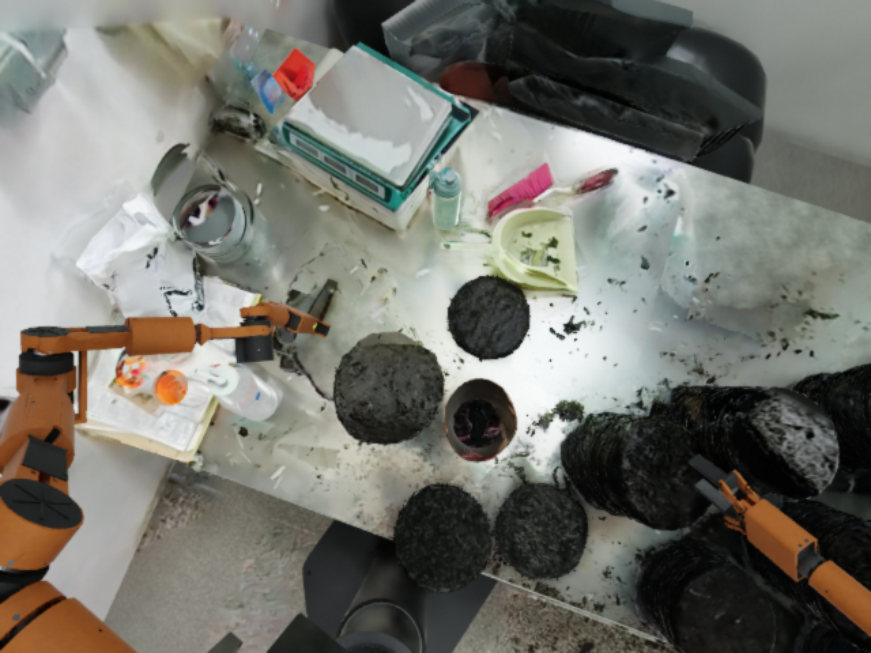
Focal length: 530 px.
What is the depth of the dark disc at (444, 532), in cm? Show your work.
Physical size ~ 21.0 cm
Opposite edges: (424, 588), (460, 491)
Size in pixels = sqrt((460 - 424)**2 + (588 - 491)**2) = 103 px
Distance = focal length * physical size / size in pixels = 530 * 21.0 / 103 = 108.1 cm
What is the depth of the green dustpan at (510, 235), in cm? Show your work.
Physical size ~ 17.8 cm
Opposite edges: (508, 279), (512, 211)
Size in pixels = sqrt((512 - 508)**2 + (279 - 211)**2) = 68 px
Distance = focal length * physical size / size in pixels = 530 * 17.8 / 68 = 138.7 cm
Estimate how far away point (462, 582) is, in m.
1.114
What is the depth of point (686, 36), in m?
1.692
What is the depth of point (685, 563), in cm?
111.6
